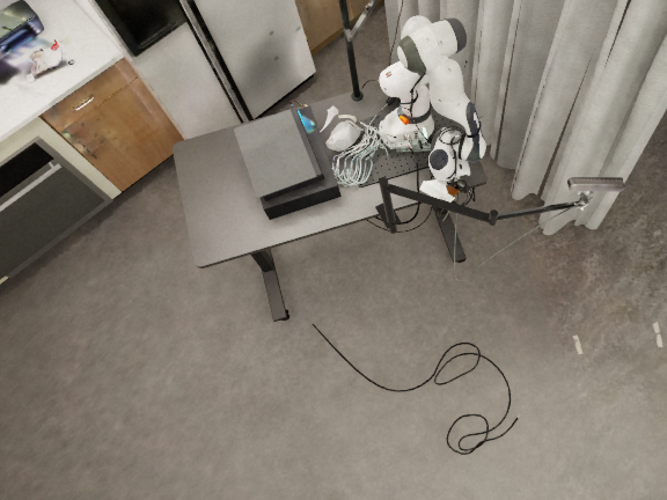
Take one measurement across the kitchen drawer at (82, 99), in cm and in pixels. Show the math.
Actual size ≈ 44.8 cm
Opposite edges: (49, 123), (130, 66)
Apparent size = sqrt((130 - 49)^2 + (123 - 66)^2) = 99 px
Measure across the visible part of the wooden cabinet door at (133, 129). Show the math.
Actual size ≈ 44.3 cm
Opposite edges: (91, 161), (161, 110)
Apparent size = sqrt((161 - 91)^2 + (161 - 110)^2) = 87 px
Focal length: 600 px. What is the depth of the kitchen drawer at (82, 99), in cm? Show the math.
Distance from the camera = focal length * actual size / apparent size = 600 * 44.8 / 99 = 271.5 cm
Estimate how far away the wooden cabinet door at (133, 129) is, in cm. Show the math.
Distance from the camera = focal length * actual size / apparent size = 600 * 44.3 / 87 = 305.5 cm
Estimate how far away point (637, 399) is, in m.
2.856
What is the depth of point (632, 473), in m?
2.739
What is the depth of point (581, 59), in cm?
231.6
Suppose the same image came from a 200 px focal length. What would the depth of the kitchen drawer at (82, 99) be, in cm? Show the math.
Distance from the camera = focal length * actual size / apparent size = 200 * 44.8 / 99 = 90.5 cm
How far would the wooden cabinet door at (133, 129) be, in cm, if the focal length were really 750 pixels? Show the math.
Distance from the camera = focal length * actual size / apparent size = 750 * 44.3 / 87 = 381.9 cm
